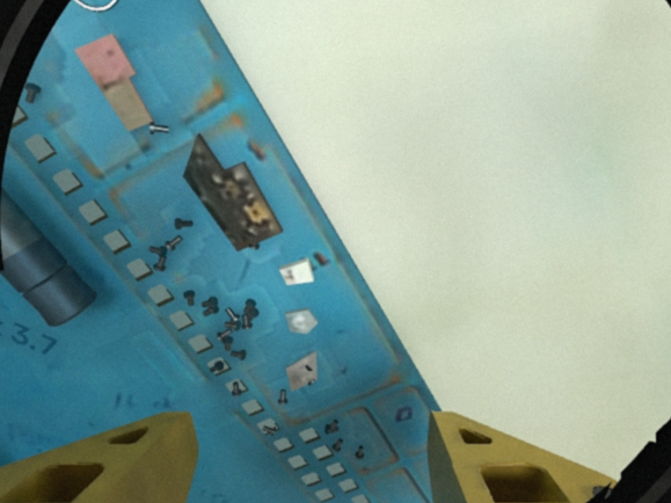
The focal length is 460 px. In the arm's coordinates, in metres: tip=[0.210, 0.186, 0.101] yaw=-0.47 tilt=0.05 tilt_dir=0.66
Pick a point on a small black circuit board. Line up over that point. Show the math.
Small black circuit board: at (247, 218)
Spot straight below the gripper: (321, 349)
Error right in the image: about -0.015 m
Error up in the image: about 0.039 m
Image right, in the arm's axes = (cos(yaw), sin(yaw)) = (cos(-0.47), sin(-0.47)) = (0.892, -0.453)
Image up, in the arm's axes = (-sin(yaw), cos(yaw)) = (0.453, 0.892)
Move = error right * image right + error up * image up = -0.015 * (0.892, -0.453) + 0.039 * (0.453, 0.892) = (0.004, 0.042) m
Goal = tip + move = (0.210, 0.186) + (0.004, 0.042) = (0.214, 0.228) m
Length of the move = sqrt(0.004^2 + 0.042^2) = 0.042 m
Already lined up (within 0.02 m)? 0.042 >= 0.02, so no
